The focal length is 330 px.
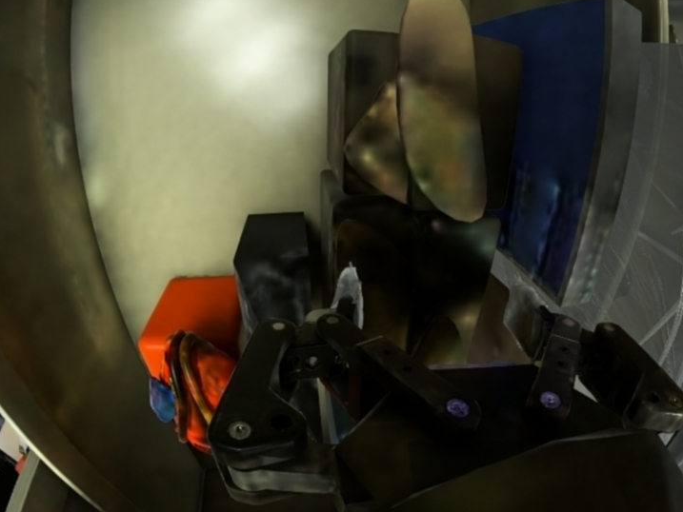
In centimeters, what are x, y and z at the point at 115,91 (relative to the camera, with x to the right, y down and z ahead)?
(-17.1, -12.3, 19.0)

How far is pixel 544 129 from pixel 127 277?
0.326 m

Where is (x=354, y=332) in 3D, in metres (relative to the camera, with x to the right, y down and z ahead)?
(0.004, 0.025, 0.107)

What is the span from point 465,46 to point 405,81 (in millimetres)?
30

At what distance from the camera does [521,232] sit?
0.485 ft

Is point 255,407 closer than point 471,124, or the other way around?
point 255,407

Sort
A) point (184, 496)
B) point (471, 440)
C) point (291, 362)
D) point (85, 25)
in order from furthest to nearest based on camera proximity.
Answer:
point (184, 496) → point (85, 25) → point (291, 362) → point (471, 440)

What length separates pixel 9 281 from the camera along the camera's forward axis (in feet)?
0.421

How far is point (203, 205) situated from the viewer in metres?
0.243

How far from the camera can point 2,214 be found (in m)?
0.123

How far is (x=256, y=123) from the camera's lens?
221 mm

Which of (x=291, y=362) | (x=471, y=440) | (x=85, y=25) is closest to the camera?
(x=471, y=440)

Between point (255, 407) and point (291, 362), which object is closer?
point (255, 407)

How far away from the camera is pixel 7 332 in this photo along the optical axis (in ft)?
0.399

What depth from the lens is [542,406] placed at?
2.56 inches

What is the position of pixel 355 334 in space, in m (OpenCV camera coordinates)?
(0.005, 0.026, 0.106)

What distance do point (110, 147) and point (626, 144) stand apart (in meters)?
0.318

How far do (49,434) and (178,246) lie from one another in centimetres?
18.2

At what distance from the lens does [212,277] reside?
26.4 centimetres

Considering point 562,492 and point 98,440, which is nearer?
point 562,492

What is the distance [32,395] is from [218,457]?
18.6 centimetres

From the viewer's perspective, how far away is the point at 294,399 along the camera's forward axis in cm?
16.5
